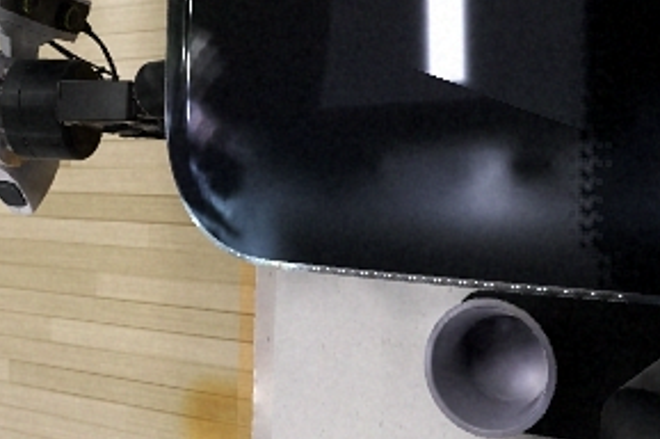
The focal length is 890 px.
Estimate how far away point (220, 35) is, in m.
0.328
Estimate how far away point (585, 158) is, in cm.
26.3
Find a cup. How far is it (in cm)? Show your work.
Pixel: (498, 380)
Edge pixels: (491, 300), (491, 438)
Apparent size = 438 - 300 = 138 px
Actual size ~ 8.4 cm
Distance from the camera = focal length * actual size / apparent size = 890 * 8.4 / 138 = 54.2 cm
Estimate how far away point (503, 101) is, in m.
0.275
